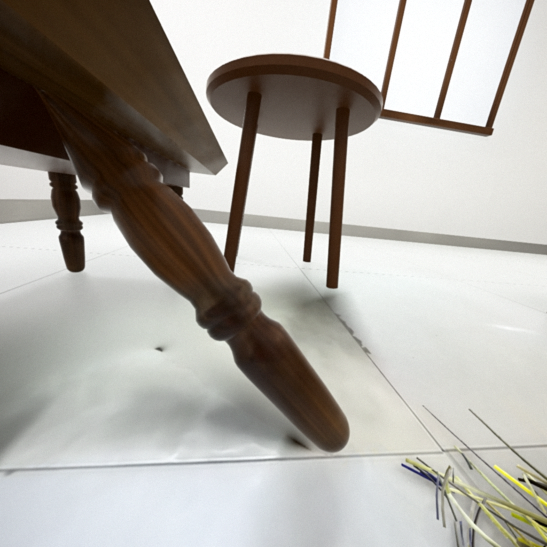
Looking through the camera, the wooden furniture near <283, 366> is about 17 cm away.
Looking through the camera, the surface at <107, 95> is about 14 cm away.
Looking through the camera, the surface at <313, 161> is about 74 cm away.
Looking through the camera, the surface at <319, 393> is about 18 cm away.
Looking through the camera, the surface at <94, 41> is about 10 cm away.
Looking through the camera, the surface at <171, 193> is about 16 cm away.
The distance between the camera and the surface at <191, 233> comes out to 16 cm.
